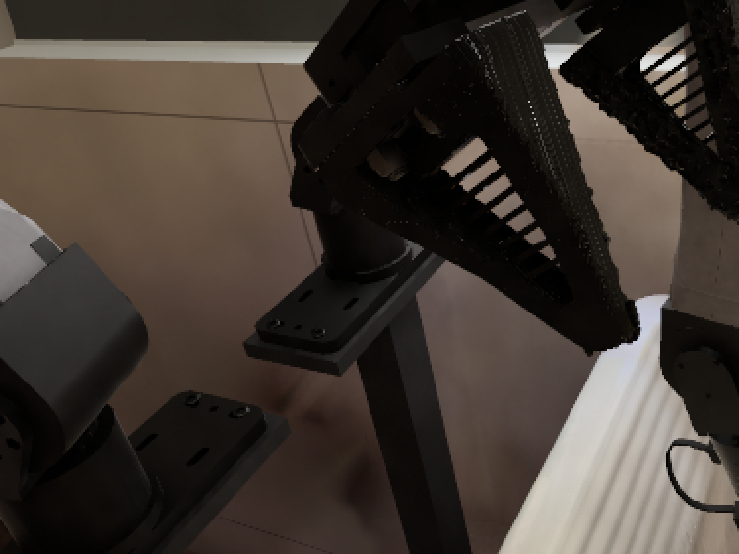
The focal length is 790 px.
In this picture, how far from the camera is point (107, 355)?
It's roughly 37.6 cm from the lens.
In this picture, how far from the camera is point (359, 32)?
It's roughly 18.5 cm from the lens.
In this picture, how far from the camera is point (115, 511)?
It's roughly 41.4 cm from the lens.
